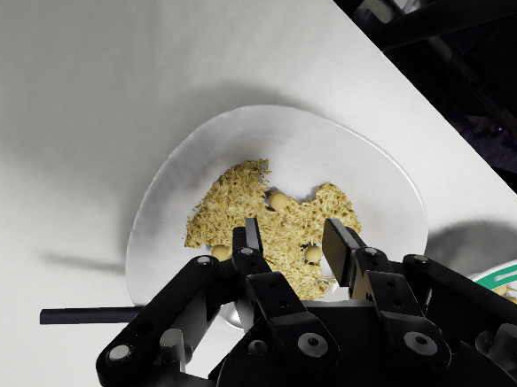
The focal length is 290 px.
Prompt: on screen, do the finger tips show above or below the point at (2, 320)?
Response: Above

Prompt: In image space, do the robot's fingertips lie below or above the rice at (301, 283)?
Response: Above

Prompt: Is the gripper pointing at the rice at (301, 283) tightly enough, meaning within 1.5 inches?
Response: No

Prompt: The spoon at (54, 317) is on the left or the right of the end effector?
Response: left

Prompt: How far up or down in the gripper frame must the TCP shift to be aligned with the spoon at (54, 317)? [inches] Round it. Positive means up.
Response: -3

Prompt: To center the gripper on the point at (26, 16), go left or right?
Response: left

